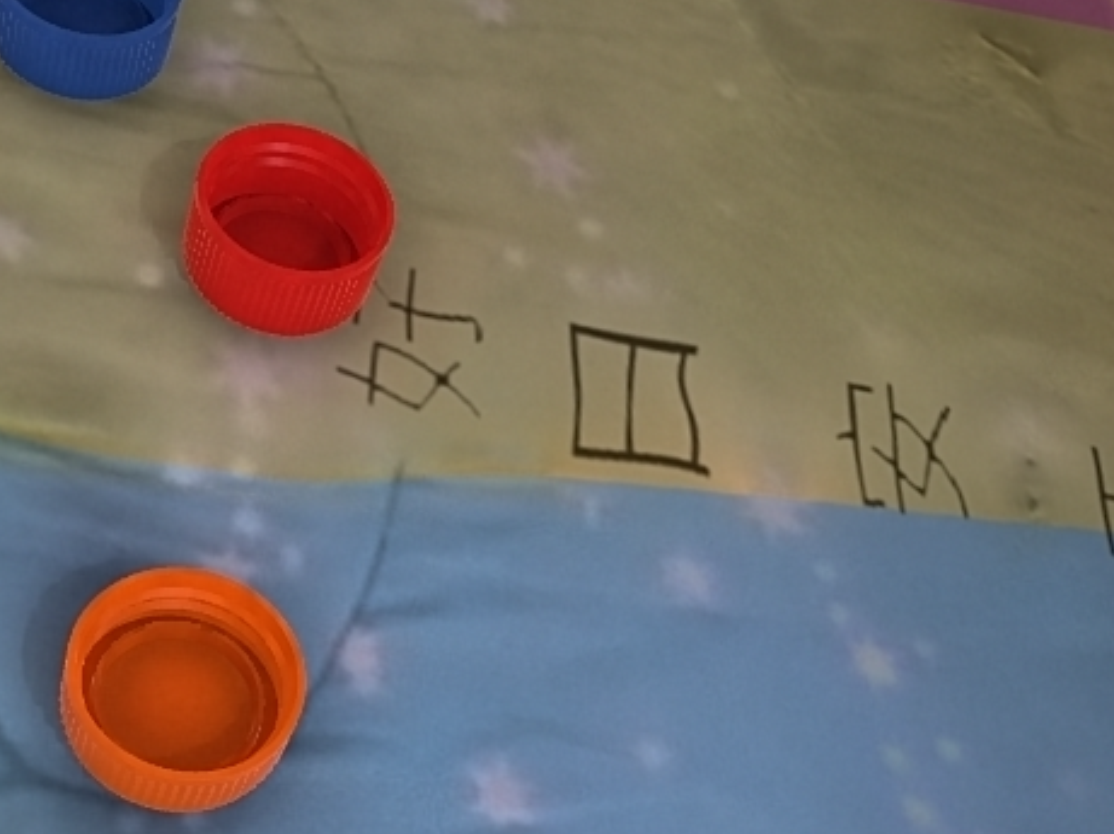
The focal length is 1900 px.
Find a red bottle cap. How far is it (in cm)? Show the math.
Location: (320, 235)
Edge pixels: (252, 328), (318, 130)
Size in the image = √((318 − 252)² + (328 − 130)²) = 209 px
Actual size ≈ 3.3 cm
Distance from the camera = focal length × actual size ÷ size in the image = 1900 × 3.3 ÷ 209 = 30.0 cm
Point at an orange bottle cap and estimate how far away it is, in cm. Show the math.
Location: (187, 649)
Edge pixels: (124, 797), (233, 580)
Size in the image = √((233 − 124)² + (797 − 580)²) = 243 px
Actual size ≈ 3.2 cm
Distance from the camera = focal length × actual size ÷ size in the image = 1900 × 3.2 ÷ 243 = 25.0 cm
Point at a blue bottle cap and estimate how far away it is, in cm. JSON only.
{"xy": [66, 37], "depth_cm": 29.1}
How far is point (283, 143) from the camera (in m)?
0.292
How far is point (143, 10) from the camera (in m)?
0.311
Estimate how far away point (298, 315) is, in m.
0.284
